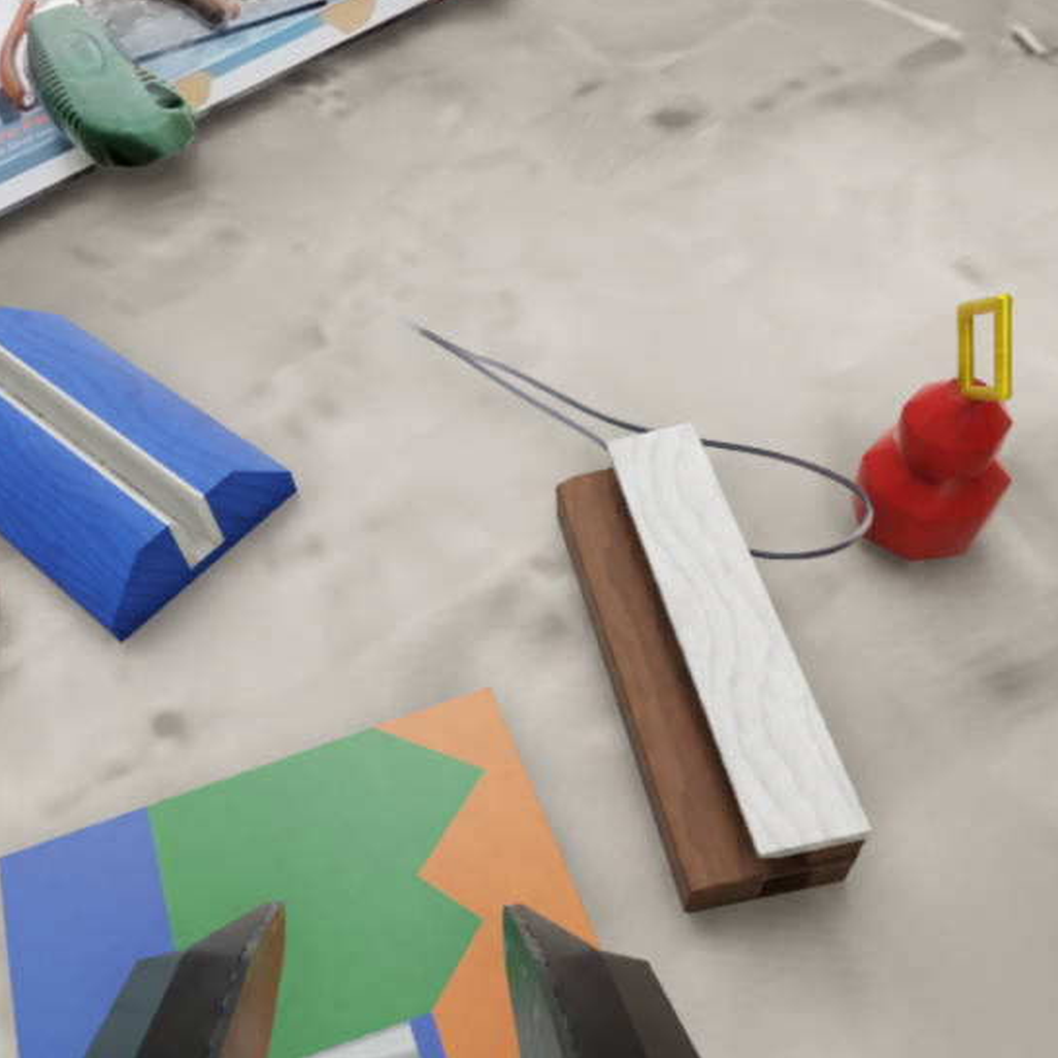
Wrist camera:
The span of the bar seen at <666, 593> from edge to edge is 38 mm.
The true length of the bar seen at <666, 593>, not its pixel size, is 109 mm.
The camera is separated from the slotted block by 291 mm.
